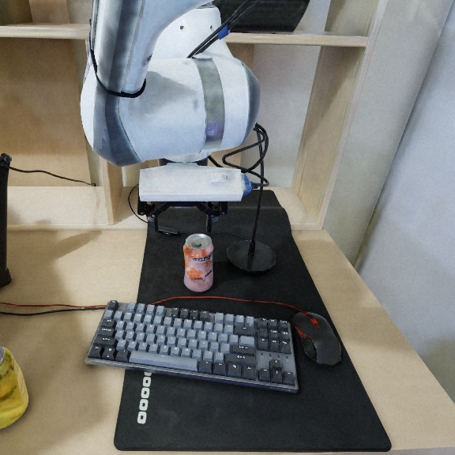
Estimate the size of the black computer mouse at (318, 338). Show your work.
Real size ≈ 10.9 cm
Opposite edges: (308, 312), (330, 367)
Apparent size = sqrt((330 - 308)^2 + (367 - 312)^2) = 59 px
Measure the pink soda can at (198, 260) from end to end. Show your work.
Real size ≈ 12.7 cm
Opposite edges: (198, 233), (198, 292)
Apparent size = 292 - 233 = 59 px
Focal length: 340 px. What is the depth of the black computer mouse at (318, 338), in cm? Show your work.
Distance = focal length * real size / apparent size = 340 * 10.9 / 59 = 62.8 cm
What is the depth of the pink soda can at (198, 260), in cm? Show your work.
Distance = focal length * real size / apparent size = 340 * 12.7 / 59 = 73.2 cm
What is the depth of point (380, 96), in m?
1.056
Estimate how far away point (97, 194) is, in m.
1.081
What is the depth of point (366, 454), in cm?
49.0
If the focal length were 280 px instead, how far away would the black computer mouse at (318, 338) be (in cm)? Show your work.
Distance = focal length * real size / apparent size = 280 * 10.9 / 59 = 51.7 cm
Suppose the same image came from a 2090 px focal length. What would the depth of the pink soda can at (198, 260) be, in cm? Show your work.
Distance = focal length * real size / apparent size = 2090 * 12.7 / 59 = 449.9 cm
